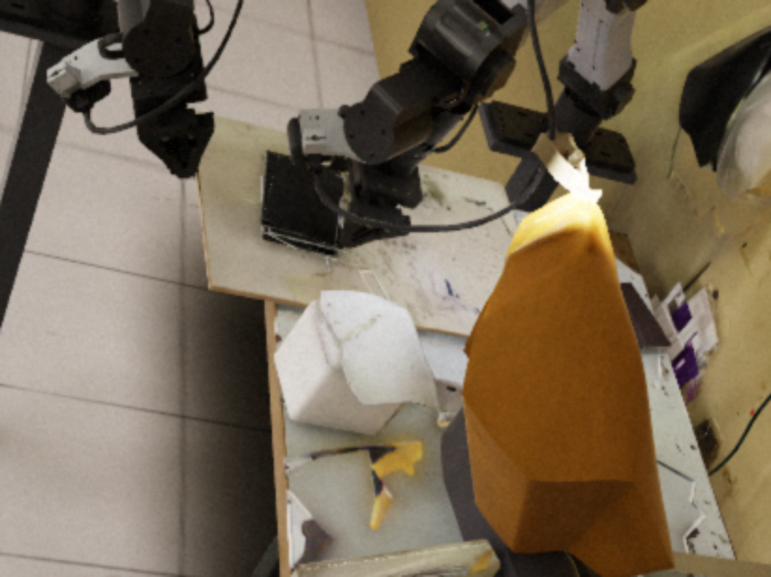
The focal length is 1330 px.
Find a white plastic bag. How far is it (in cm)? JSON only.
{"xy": [764, 175], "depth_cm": 160.4}
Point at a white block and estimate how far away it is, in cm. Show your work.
Location: (314, 351)
Edges: (287, 338), (367, 434)
Apparent size = √((367 − 287)² + (434 − 338)²) = 125 px
True size ≈ 11.5 cm
Depth = focal length × true size ÷ apparent size = 1330 × 11.5 ÷ 125 = 122.4 cm
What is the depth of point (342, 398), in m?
1.18
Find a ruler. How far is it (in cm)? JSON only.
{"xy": [732, 570], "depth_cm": 131.6}
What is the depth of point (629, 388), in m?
1.10
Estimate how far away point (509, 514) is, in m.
1.09
